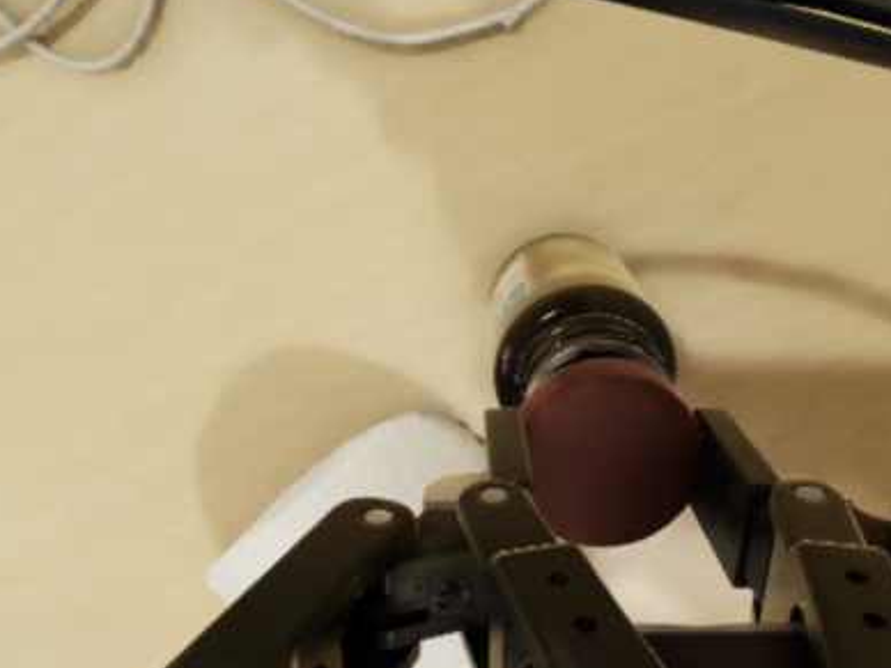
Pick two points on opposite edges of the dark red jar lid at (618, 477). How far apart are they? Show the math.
True size ≈ 4.1 cm
Endpoints: (601, 358), (629, 544)
Size in the image = √((629 - 601)² + (544 - 358)²) = 188 px
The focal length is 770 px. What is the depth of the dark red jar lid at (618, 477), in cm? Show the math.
Distance from the camera = focal length × true size / size in the image = 770 × 4.1 / 188 = 16.8 cm
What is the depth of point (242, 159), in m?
0.235
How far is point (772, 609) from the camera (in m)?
0.119
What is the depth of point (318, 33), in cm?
22.1
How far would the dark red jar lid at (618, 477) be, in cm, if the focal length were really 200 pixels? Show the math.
Distance from the camera = focal length × true size / size in the image = 200 × 4.1 / 188 = 4.4 cm
